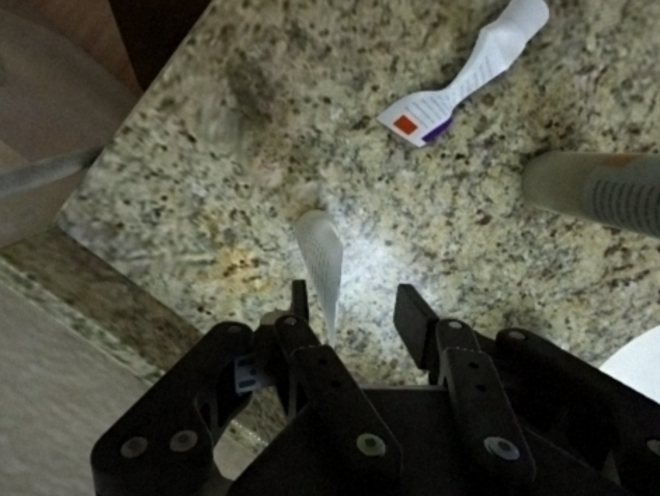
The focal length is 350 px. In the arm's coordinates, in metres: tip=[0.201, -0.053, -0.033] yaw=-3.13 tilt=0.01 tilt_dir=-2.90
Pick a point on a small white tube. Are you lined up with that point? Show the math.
Small white tube: at (527, 18)
Where the gripper would land: (339, 273)
Error right in the picture ≈ 0.140 m
Error up in the picture ≈ 0.162 m
Picture right, in the arm's axes = (cos(yaw), sin(yaw)) = (cos(-3.13), sin(-3.13)) = (-1.000, -0.012)
Picture up, in the arm's axes = (-sin(yaw), cos(yaw)) = (0.012, -1.000)
Move = error right · picture right + error up · picture up = 0.140 · (-1.000, -0.012) + 0.162 · (0.012, -1.000) = (-0.138, -0.164) m
Target = tip + move = (0.201, -0.053) + (-0.138, -0.164) = (0.063, -0.217) m
Length of the move = √((-0.138)² + (-0.164)²) = 0.214 m
Lined up (within 0.02 m)? 0.214 ≥ 0.02, so no
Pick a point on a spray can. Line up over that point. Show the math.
Spray can: at (558, 180)
Where the gripper would land: (339, 273)
Error right in the picture ≈ 0.182 m
Error up in the picture ≈ 0.048 m
Picture right, in the arm's axes = (cos(yaw), sin(yaw)) = (cos(-3.13), sin(-3.13)) = (-1.000, -0.012)
Picture up, in the arm's axes = (-sin(yaw), cos(yaw)) = (0.012, -1.000)
Move = error right · picture right + error up · picture up = 0.182 · (-1.000, -0.012) + 0.048 · (0.012, -1.000) = (-0.181, -0.050) m
Target = tip + move = (0.201, -0.053) + (-0.181, -0.050) = (0.020, -0.103) m
Length of the move = √((-0.181)² + (-0.050)²) = 0.188 m
Lined up before the move (within 0.02 m)? 0.188 ≥ 0.02, so no
